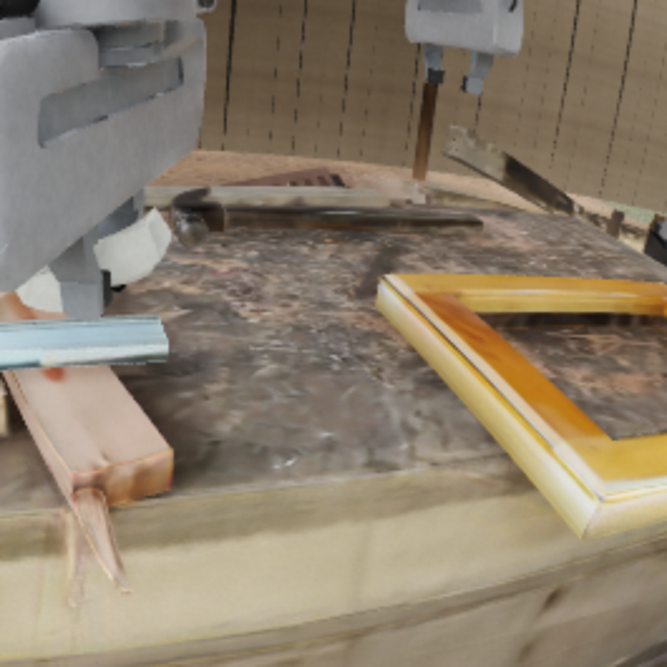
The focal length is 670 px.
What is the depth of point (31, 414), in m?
0.312
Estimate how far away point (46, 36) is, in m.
0.177
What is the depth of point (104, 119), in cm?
22.5
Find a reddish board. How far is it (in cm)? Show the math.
Position in the image: (122, 441)
Edge pixels: (60, 485), (158, 433)
Apparent size = sqrt((158 - 60)^2 + (485 - 433)^2) = 111 px
Actual size: about 5.1 cm
Distance = focal length * actual size / apparent size = 670 * 5.1 / 111 = 30.8 cm
